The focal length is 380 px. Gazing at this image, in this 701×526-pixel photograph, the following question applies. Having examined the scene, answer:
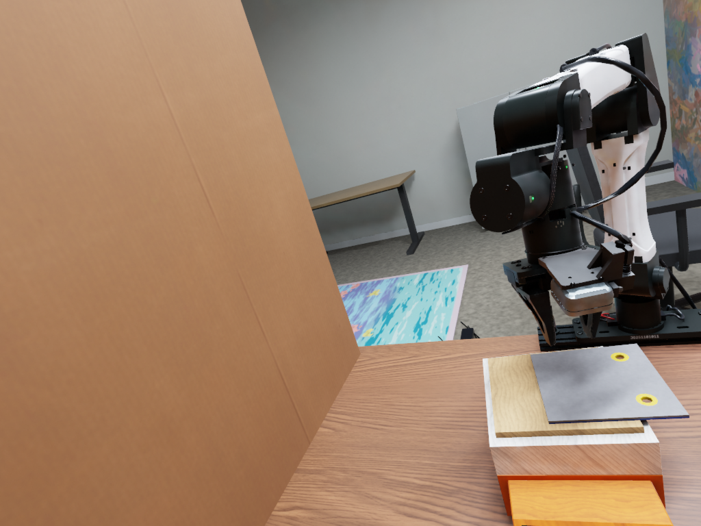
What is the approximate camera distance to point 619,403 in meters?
0.403

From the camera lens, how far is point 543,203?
0.367m

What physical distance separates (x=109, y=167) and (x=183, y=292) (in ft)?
0.553

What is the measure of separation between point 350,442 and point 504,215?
488 mm

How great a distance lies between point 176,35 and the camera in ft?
1.787

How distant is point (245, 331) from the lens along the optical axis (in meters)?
0.580

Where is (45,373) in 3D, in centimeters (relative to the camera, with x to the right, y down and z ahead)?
(-27.7, 10.0, 34.4)

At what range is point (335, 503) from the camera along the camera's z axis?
554mm

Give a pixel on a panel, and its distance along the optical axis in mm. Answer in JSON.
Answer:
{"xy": [605, 393], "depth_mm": 421}

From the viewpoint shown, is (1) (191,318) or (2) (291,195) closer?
(1) (191,318)

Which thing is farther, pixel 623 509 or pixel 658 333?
pixel 658 333

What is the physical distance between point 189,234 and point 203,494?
0.331 meters

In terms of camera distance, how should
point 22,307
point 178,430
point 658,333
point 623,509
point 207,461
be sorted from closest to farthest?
point 22,307
point 623,509
point 178,430
point 207,461
point 658,333

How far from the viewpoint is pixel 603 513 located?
366mm

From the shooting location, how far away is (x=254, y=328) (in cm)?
59.9

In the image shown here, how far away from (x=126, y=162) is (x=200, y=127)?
0.479 ft

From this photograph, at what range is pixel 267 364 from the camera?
0.614 metres

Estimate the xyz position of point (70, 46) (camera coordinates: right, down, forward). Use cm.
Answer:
(-30.1, -23.2, 40.8)
